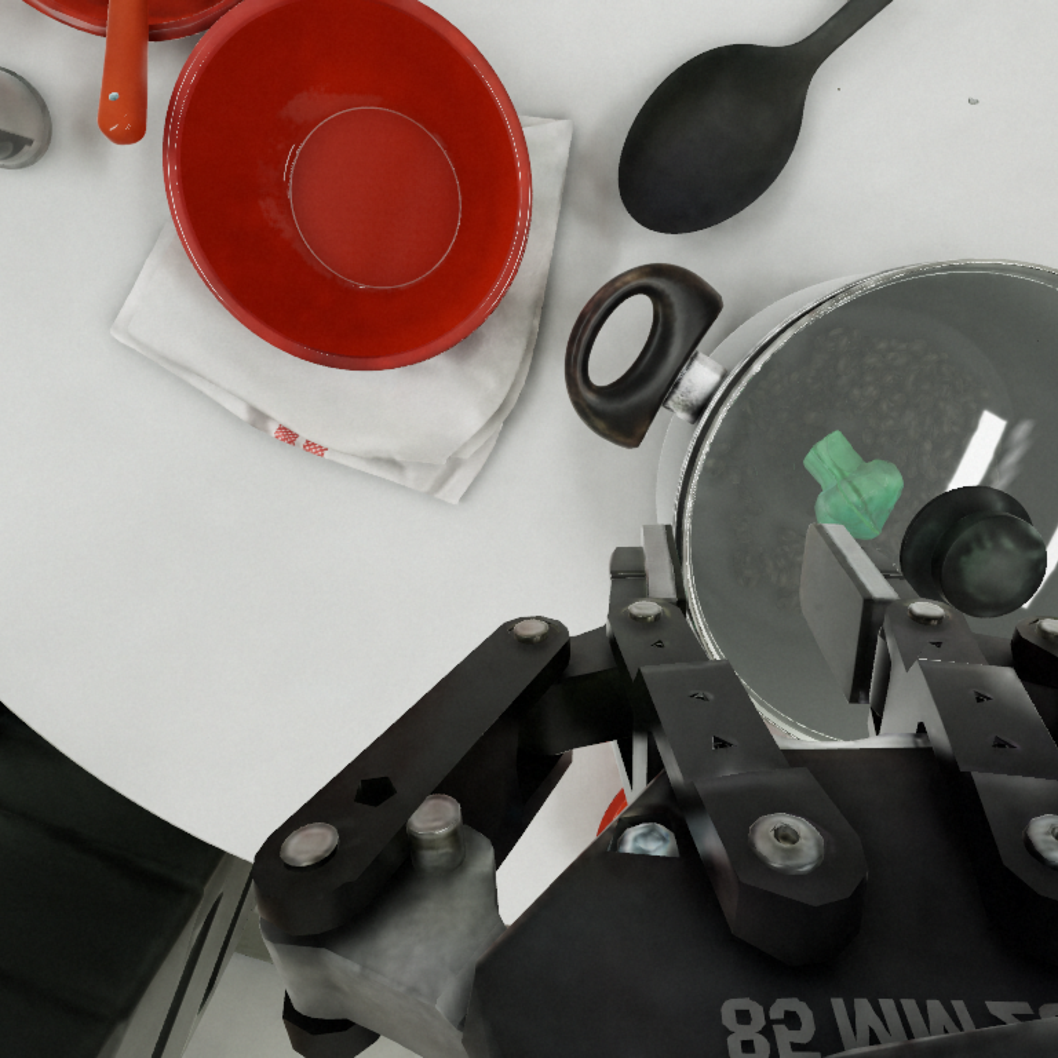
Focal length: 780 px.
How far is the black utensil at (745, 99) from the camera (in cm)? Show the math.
Actual span ≈ 6.7 cm
Edges: (687, 61), (798, 133)
Span in pixels = √((798 - 687)² + (133 - 61)²) = 132 px
Distance = focal length × actual span / span in pixels = 780 × 6.7 / 132 = 39.6 cm
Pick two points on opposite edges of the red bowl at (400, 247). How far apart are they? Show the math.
Actual span ≈ 16.3 cm
Edges: (163, 185), (532, 185)
Span in pixels = 532 - 163 = 369 px
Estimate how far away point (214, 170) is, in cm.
36.3
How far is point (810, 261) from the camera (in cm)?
43.3
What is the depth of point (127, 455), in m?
0.442
